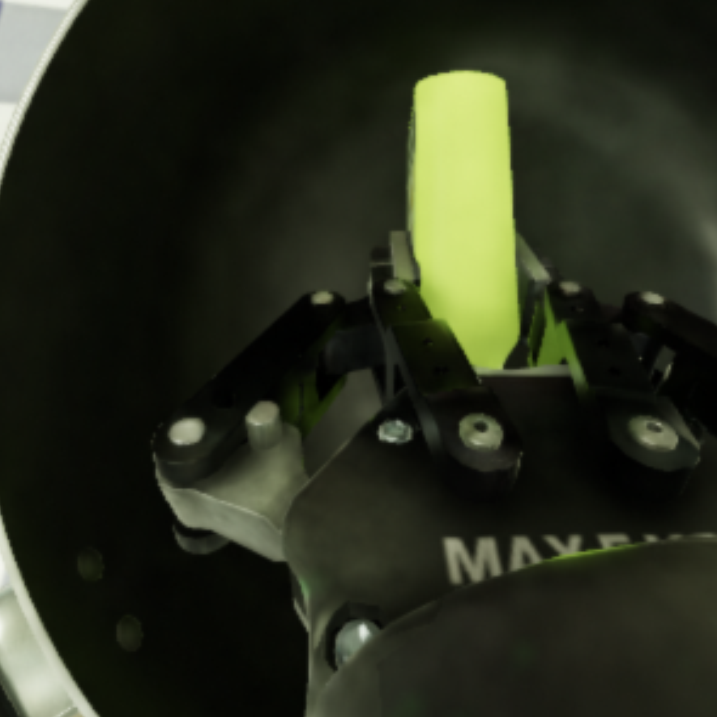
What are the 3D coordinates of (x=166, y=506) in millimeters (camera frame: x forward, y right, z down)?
(156, -58, 43)

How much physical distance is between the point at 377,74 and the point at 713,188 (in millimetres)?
139

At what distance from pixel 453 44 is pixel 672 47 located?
0.077 metres

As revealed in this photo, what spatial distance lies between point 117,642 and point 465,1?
21.4 centimetres

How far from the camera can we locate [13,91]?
0.192m

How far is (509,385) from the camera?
9.6 cm

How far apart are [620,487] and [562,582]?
0.040 m

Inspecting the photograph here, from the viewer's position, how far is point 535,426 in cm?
8.8

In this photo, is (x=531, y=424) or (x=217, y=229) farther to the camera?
(x=217, y=229)

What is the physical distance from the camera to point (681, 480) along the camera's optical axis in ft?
0.232

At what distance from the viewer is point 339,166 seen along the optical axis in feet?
0.627

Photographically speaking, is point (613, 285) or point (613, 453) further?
point (613, 285)

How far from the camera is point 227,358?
0.195 metres

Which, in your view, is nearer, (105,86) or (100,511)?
(105,86)

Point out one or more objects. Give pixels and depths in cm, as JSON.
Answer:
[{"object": "green bottle", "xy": [463, 288], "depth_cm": 13.2}]

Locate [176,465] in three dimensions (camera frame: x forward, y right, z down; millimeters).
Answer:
(79, -28, 15)

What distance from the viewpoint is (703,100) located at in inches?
6.54

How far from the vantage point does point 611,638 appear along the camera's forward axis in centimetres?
3.7
